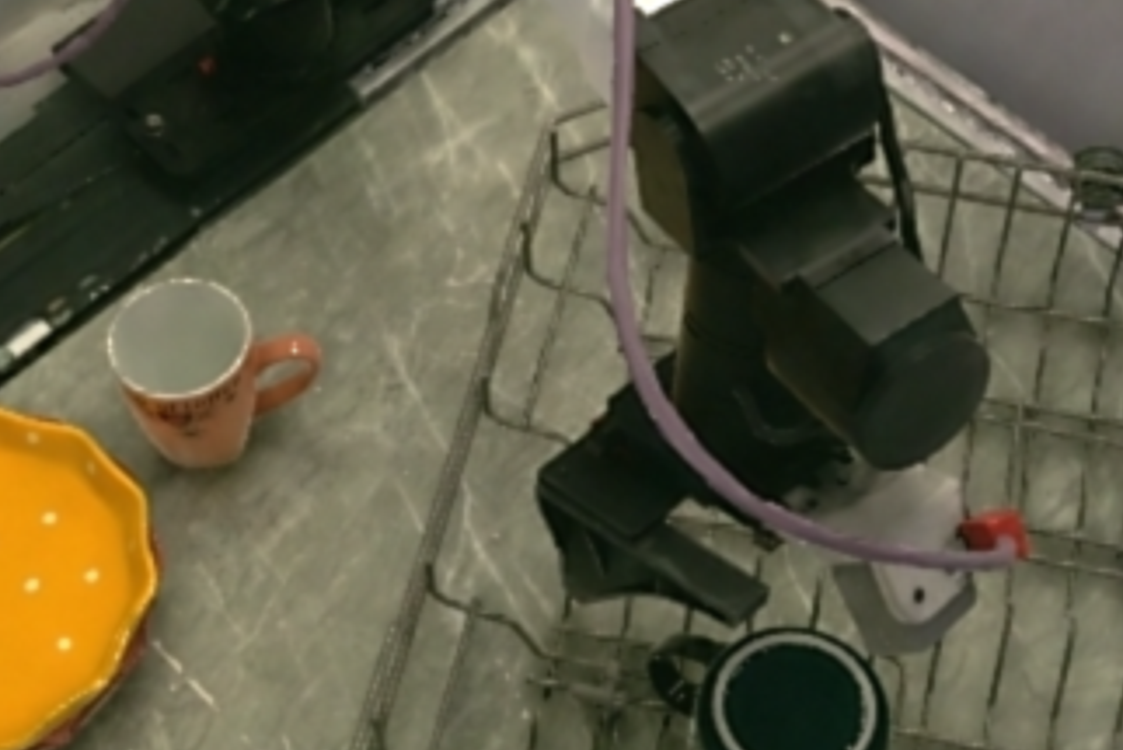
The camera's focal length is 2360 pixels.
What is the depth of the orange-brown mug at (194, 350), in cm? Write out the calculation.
Real size ≈ 9.0 cm
Edge pixels: (140, 293), (258, 418)
Size in pixels = sqrt((258 - 140)^2 + (418 - 293)^2) = 172 px
Distance = focal length * real size / size in pixels = 2360 * 9.0 / 172 = 123.5 cm
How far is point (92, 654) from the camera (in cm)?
109.9
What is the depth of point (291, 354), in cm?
114.4
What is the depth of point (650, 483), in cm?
91.1
